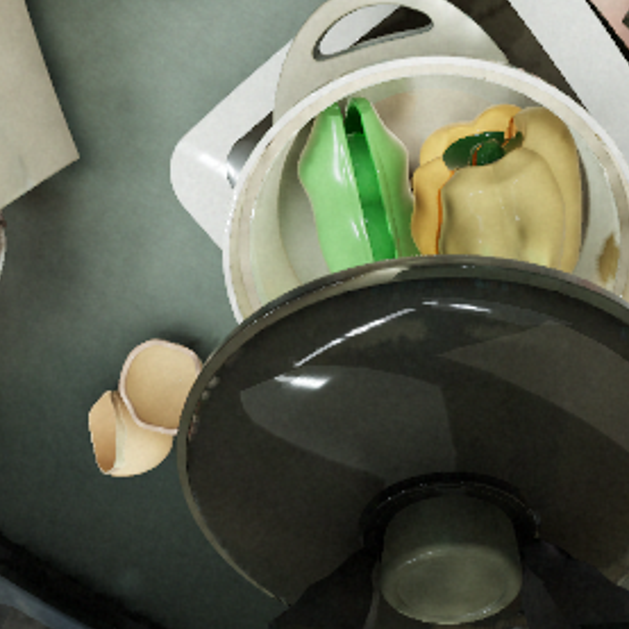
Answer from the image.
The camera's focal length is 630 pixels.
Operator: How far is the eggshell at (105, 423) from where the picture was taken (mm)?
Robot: 321 mm.
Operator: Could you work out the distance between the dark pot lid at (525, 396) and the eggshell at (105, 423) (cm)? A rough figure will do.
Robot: I get 27 cm.
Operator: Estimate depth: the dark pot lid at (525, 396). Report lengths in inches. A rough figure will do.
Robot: Its depth is about 4 in.
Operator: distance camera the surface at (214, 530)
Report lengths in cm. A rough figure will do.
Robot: I'd estimate 14 cm.
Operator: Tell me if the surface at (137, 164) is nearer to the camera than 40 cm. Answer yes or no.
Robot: Yes.
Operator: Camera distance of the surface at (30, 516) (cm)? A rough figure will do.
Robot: That's 40 cm.
